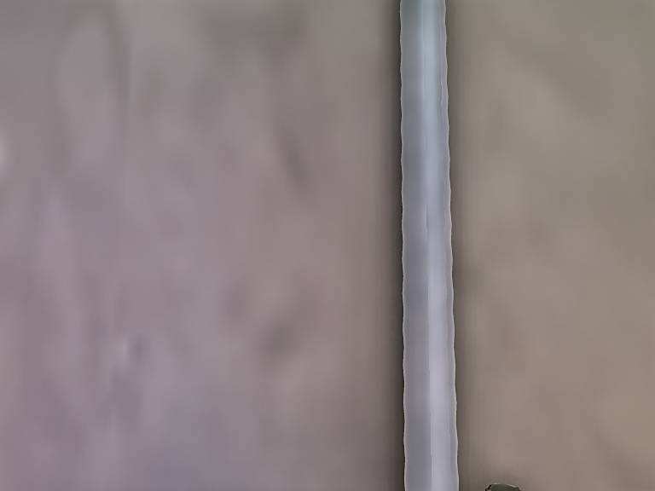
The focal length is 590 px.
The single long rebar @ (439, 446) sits 9 cm from the camera.
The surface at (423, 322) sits 10 cm from the camera.
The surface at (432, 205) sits 10 cm from the camera.
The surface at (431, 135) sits 10 cm from the camera.
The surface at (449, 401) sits 9 cm from the camera.
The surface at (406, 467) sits 9 cm from the camera.
